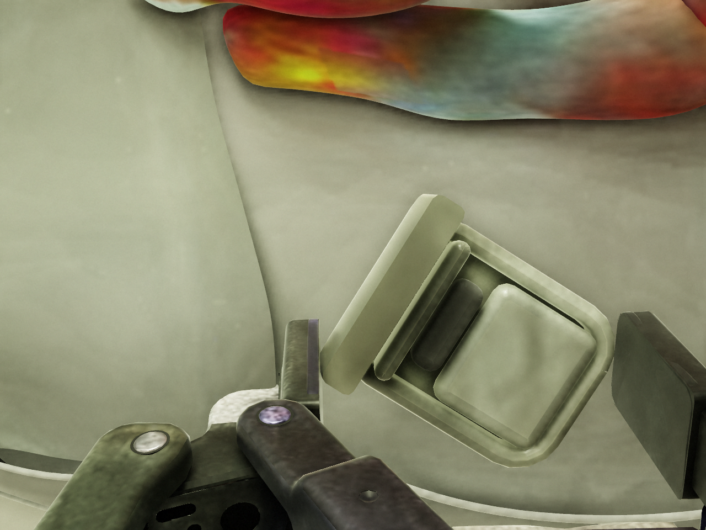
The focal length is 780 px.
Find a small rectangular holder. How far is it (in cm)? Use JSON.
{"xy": [491, 370], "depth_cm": 15.9}
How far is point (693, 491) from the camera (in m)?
0.137
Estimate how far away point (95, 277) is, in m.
0.191
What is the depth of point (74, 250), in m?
0.189
